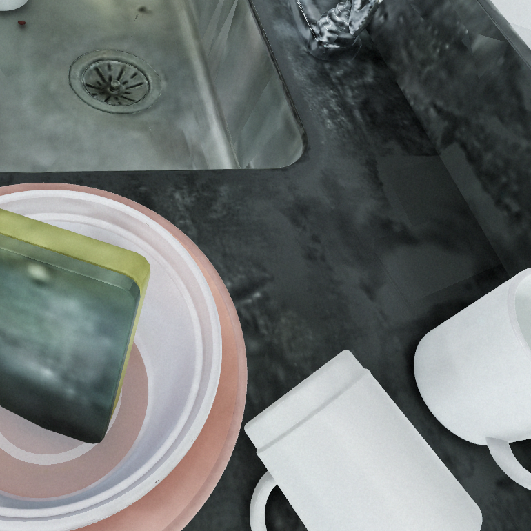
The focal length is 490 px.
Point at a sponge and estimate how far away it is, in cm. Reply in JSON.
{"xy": [21, 298], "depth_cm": 17.4}
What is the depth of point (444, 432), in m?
0.297
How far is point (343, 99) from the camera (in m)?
0.452
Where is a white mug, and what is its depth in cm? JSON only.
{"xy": [393, 510], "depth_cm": 20.1}
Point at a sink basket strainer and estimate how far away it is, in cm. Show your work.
Pixel: (103, 83)
Opposite edges: (83, 83), (146, 83)
Span in pixels = 146 - 83 = 63 px
True span ≈ 8.0 cm
Depth = focal length · true span / span in pixels = 490 · 8.0 / 63 = 62.2 cm
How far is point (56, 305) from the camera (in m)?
0.172
